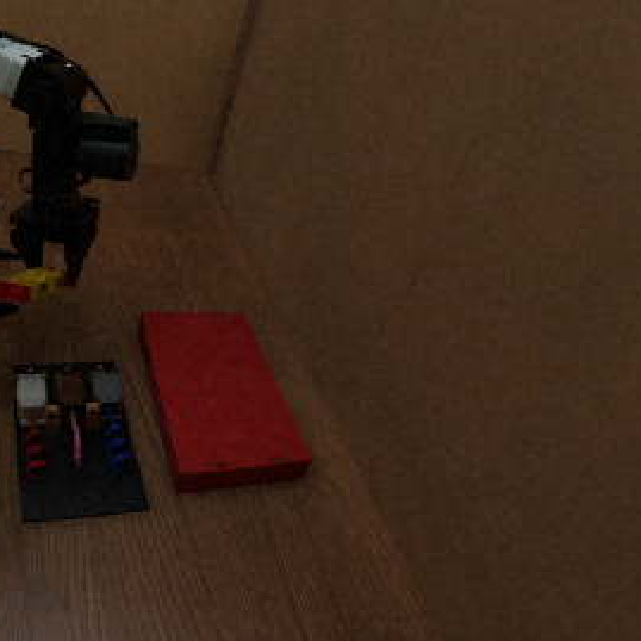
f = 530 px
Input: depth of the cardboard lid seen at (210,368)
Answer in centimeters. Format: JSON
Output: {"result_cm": 73}
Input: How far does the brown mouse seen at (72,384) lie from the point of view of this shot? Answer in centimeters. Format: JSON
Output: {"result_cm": 61}
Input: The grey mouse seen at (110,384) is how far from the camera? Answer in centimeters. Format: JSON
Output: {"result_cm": 63}
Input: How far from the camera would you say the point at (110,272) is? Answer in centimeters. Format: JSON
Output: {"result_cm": 89}
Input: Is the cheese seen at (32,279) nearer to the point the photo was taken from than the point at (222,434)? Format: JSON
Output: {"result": true}
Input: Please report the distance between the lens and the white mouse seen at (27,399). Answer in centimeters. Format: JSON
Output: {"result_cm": 57}
